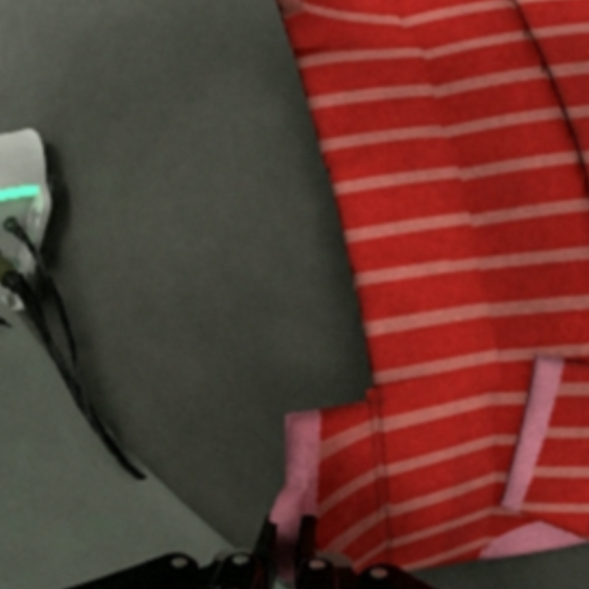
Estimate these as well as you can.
Need to know if the spot at pixel <97, 88> is further from the camera than the spot at pixel <583, 46>. Yep.
Say the depth of the spot at pixel <20, 208>. Give it in cm. Use a full sentence. Measured from the camera, the spot at pixel <20, 208> is 35.6 cm away.
Which has the larger distance to the camera, the spot at pixel <153, 463> or the spot at pixel <236, 489>? Use a full sentence. Out of the spot at pixel <153, 463> and the spot at pixel <236, 489>, the one further from the camera is the spot at pixel <153, 463>.
Which of these two is further from the camera: the spot at pixel <35, 173>, the spot at pixel <417, 505>? Use a full sentence. When the spot at pixel <35, 173> and the spot at pixel <417, 505> are compared by camera distance, the farther is the spot at pixel <35, 173>.
